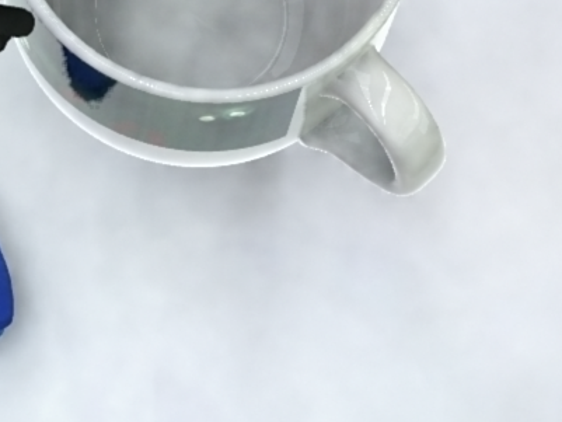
Q: Say the depth of the point at (x=458, y=98). Give it in centimetres. Round it.
A: 111 centimeters
Q: The point at (x=346, y=421) — depth (centimetres)? Round it.
A: 106 centimeters
Q: Give me the depth of the point at (x=136, y=401). Give it in centimetres. Round it.
A: 106 centimeters
Q: Quick one: depth of the point at (x=464, y=307) (centimetres)? Round it.
A: 108 centimeters
Q: What's the depth of the point at (x=558, y=63) in this frame (centimetres)? Round it.
A: 111 centimeters
